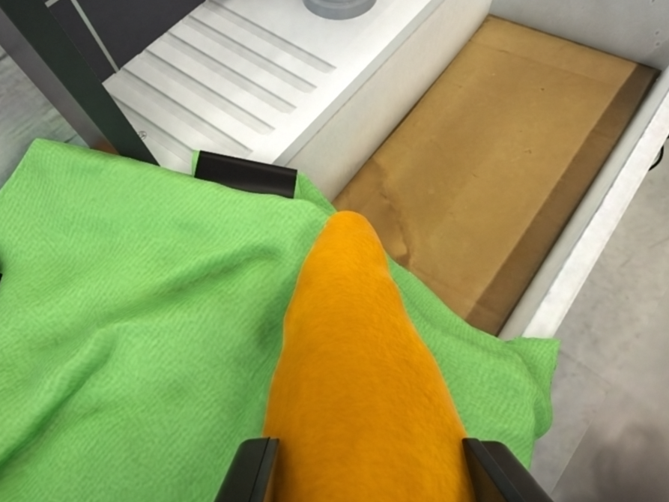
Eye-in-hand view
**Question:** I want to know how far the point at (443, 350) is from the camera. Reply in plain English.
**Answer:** The camera is separated from the point at (443, 350) by 186 millimetres.

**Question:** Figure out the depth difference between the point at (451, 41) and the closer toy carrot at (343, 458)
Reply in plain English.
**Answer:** The additional distance from the camera to the point at (451, 41), beyond the toy carrot at (343, 458), is 293 millimetres.

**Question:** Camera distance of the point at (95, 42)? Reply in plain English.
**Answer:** Along the camera's viewing axis, the point at (95, 42) is 238 millimetres out.

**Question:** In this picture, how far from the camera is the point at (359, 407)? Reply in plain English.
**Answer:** The depth of the point at (359, 407) is 71 millimetres.

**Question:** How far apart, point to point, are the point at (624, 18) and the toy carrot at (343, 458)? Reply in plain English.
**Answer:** The estimated distance from the toy carrot at (343, 458) to the point at (624, 18) is 404 millimetres.

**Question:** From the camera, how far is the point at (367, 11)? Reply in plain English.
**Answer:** The distance from the camera to the point at (367, 11) comes out to 272 millimetres.

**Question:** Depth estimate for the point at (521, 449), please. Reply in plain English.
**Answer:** Measured from the camera, the point at (521, 449) is 165 millimetres away.

